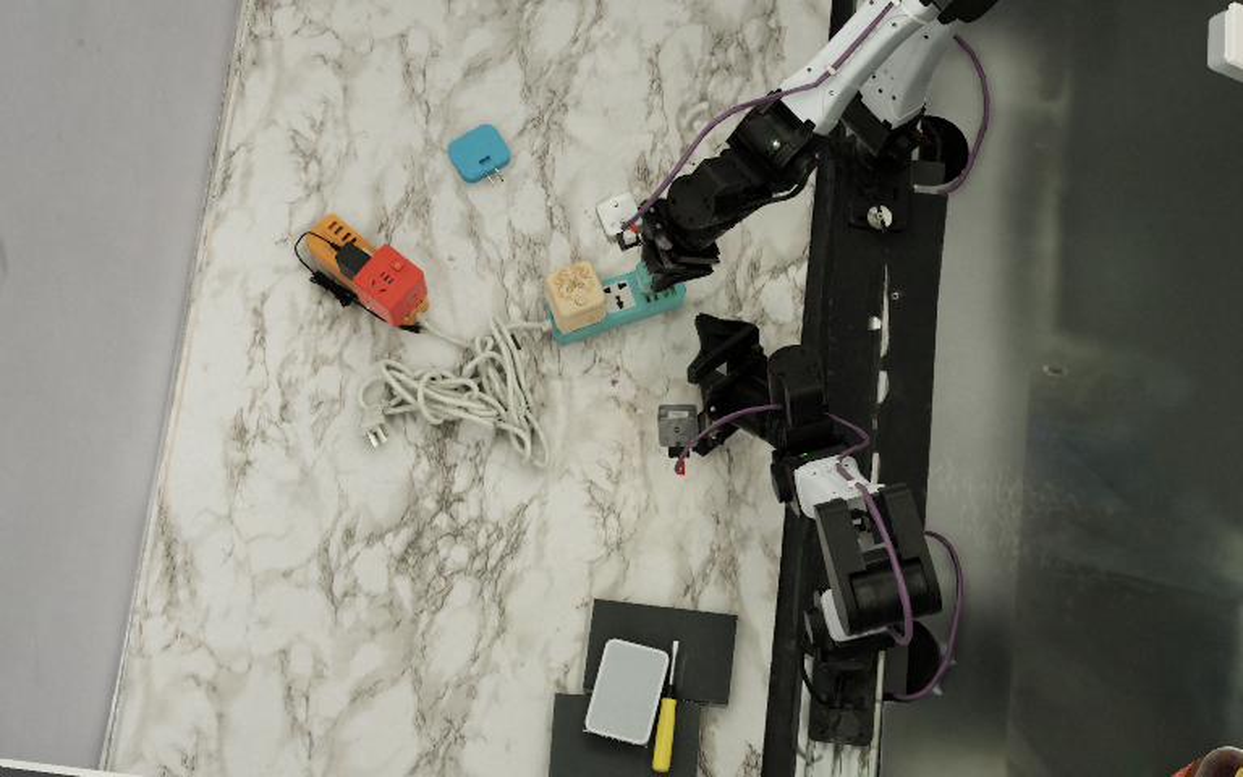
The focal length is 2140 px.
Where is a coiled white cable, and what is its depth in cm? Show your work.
Location: (432, 407)
Endpoints: (359, 406), (478, 388)
Size in the image = sqrt((478 - 359)^2 + (406 - 388)^2) = 120 px
Actual size ≈ 14.4 cm
Depth = focal length * actual size / size in the image = 2140 * 14.4 / 120 = 256.8 cm
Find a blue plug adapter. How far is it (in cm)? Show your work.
Location: (476, 148)
Endpoints: (458, 171), (506, 144)
Size in the image = sqrt((506 - 458)^2 + (171 - 144)^2) = 55 px
Actual size ≈ 6.6 cm
Depth = focal length * actual size / size in the image = 2140 * 6.6 / 55 = 256.8 cm
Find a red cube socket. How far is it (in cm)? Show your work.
Location: (403, 284)
Endpoints: (366, 264), (415, 307)
Size in the image = sqrt((415 - 366)^2 + (307 - 264)^2) = 65 px
Actual size ≈ 7.6 cm
Depth = focal length * actual size / size in the image = 2140 * 7.6 / 65 = 250.2 cm
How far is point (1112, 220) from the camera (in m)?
2.524
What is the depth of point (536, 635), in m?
2.374
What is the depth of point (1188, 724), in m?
2.336
